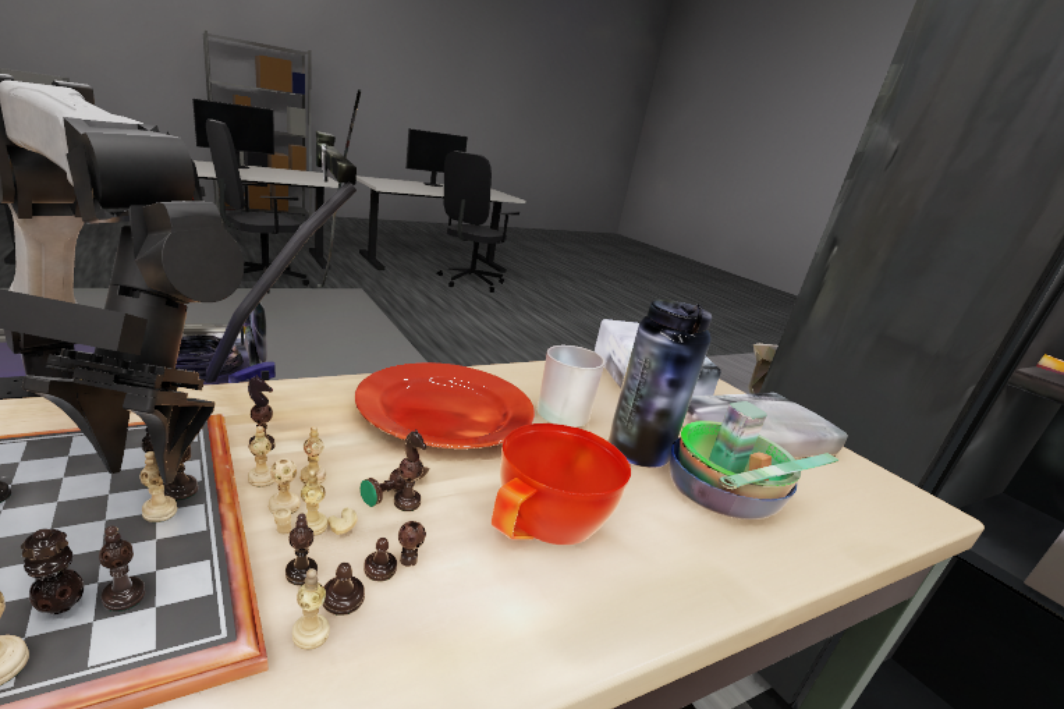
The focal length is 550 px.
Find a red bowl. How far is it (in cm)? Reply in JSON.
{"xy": [545, 479], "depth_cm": 65.8}
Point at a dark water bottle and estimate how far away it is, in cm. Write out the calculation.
Position in the image: (634, 426)
Edges: (638, 466), (675, 328)
Size in the image = √((675 - 638)² + (466 - 328)²) = 143 px
True size ≈ 19.1 cm
Distance from the camera = focal length × true size / size in the image = 550 × 19.1 / 143 = 73.5 cm
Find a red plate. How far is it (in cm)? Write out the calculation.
Position in the image: (478, 410)
Edges: (355, 394), (534, 417)
Size in the image = √((534 - 355)² + (417 - 394)²) = 180 px
True size ≈ 25.4 cm
Distance from the camera = focal length × true size / size in the image = 550 × 25.4 / 180 = 77.6 cm
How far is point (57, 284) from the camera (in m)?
0.681
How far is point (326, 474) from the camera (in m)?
0.628
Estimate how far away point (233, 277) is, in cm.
40.5
